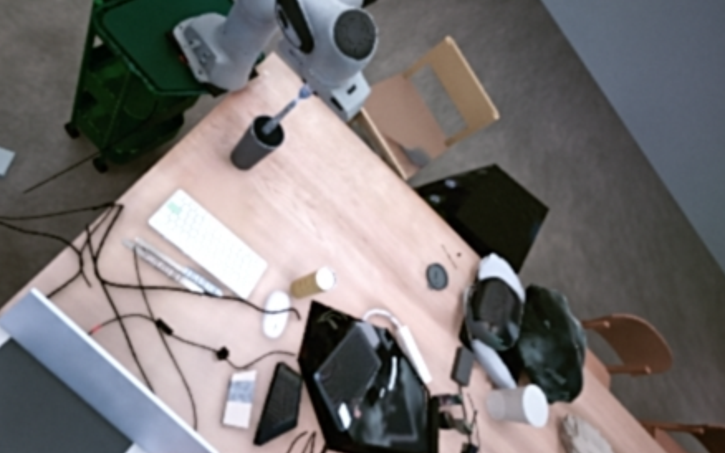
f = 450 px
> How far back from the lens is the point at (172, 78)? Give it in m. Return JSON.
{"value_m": 1.087}
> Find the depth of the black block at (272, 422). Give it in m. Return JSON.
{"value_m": 0.953}
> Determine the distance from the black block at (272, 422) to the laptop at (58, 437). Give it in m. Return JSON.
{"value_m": 0.402}
